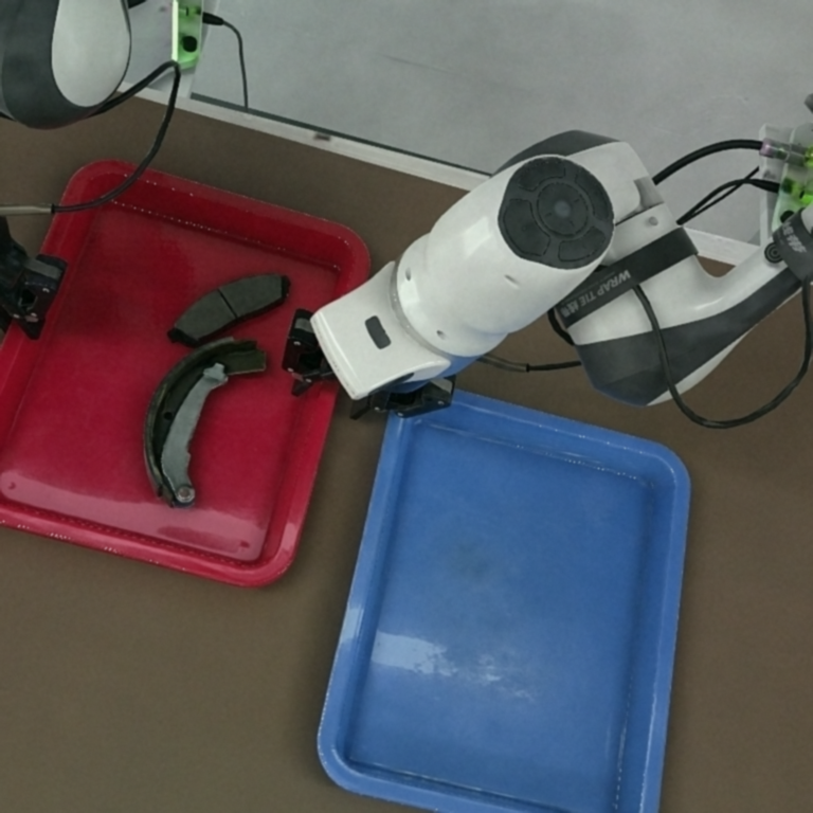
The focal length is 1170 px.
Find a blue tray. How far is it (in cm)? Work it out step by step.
Pixel: (527, 563)
Opposite edges: (352, 580), (674, 651)
Span in the image = sqrt((674 - 352)**2 + (651 - 580)**2) = 330 px
Actual span ~ 26.2 cm
Depth = focal length * actual span / span in the image = 1170 * 26.2 / 330 = 92.9 cm
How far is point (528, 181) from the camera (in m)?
0.666
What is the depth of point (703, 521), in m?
1.016
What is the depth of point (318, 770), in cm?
87.5
